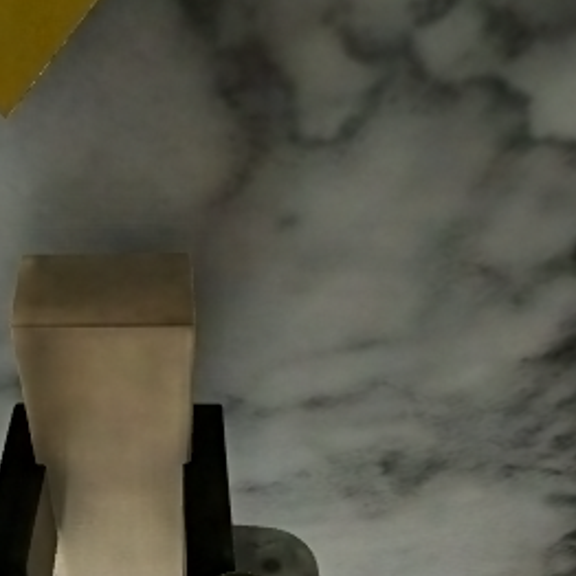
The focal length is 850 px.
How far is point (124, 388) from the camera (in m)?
0.120
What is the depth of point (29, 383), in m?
0.119
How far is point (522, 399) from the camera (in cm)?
16.4
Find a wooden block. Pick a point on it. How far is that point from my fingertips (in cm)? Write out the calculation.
Where the fingertips would meet: at (120, 444), depth ~ 15.2 cm
Wooden block: at (111, 341), depth ~ 11.3 cm
Ahead = object depth - fingertip depth = 11.3 - 15.2 = -3.9 cm
Right of the fingertips ~ 0.1 cm
Down from the fingertips ~ -1.7 cm
Distance = sqrt(ahead**2 + right**2 + down**2) = sqrt((-3.9)**2 + 0.1**2 + (-1.7)**2) = 4.3 cm
